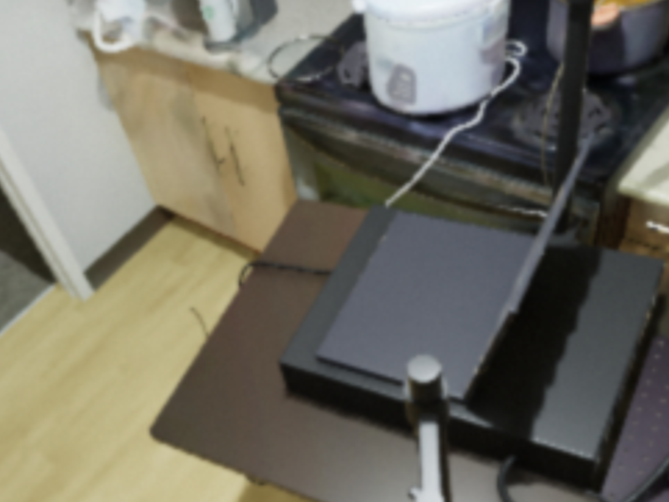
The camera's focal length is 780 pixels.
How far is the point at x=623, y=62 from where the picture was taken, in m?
1.62

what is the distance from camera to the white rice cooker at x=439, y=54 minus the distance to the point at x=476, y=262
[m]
0.24

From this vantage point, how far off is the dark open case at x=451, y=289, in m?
1.26

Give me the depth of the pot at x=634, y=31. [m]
1.58

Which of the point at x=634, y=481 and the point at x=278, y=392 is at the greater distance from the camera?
point at x=278, y=392

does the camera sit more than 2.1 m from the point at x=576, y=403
no

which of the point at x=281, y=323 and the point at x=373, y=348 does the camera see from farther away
point at x=281, y=323

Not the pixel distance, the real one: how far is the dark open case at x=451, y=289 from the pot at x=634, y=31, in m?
0.66

